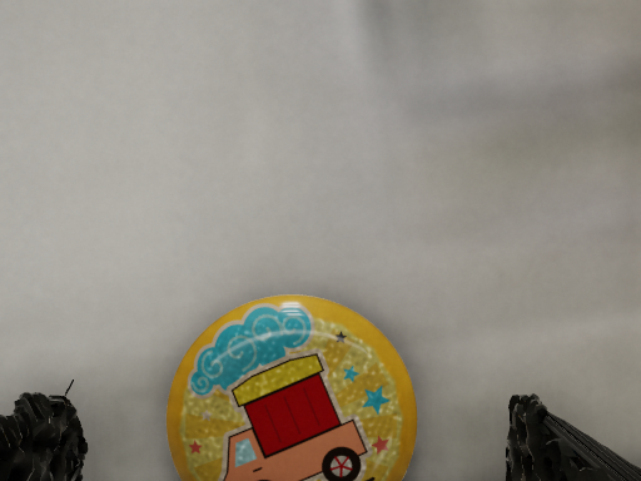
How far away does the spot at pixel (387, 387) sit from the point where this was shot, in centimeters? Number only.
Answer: 9.8
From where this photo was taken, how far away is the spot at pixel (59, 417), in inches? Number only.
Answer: 3.4
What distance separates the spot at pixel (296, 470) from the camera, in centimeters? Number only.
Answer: 9.7
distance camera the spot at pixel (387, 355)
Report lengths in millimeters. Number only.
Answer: 99
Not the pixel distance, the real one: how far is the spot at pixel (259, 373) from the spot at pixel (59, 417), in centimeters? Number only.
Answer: 3.0
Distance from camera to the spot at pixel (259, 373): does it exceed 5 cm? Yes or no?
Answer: Yes
